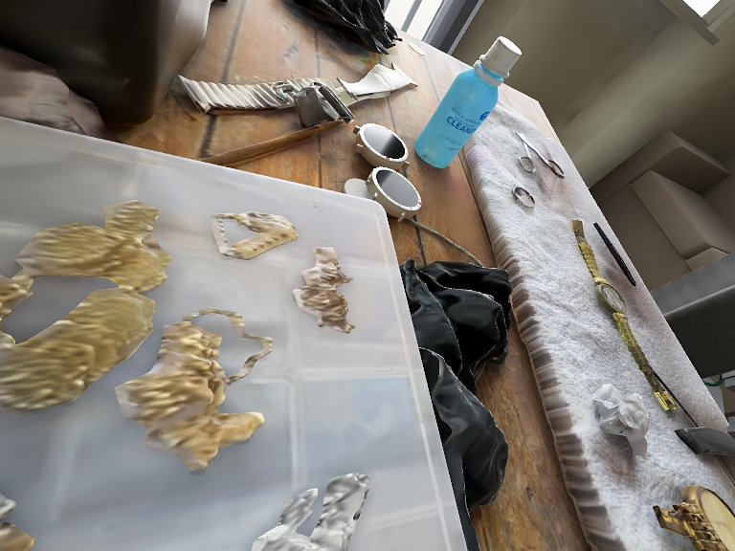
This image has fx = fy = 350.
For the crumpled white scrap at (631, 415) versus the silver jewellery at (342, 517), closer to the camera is the silver jewellery.
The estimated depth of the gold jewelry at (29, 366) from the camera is four inches.
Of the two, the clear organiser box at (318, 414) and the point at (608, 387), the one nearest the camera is the clear organiser box at (318, 414).
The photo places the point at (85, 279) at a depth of four inches.
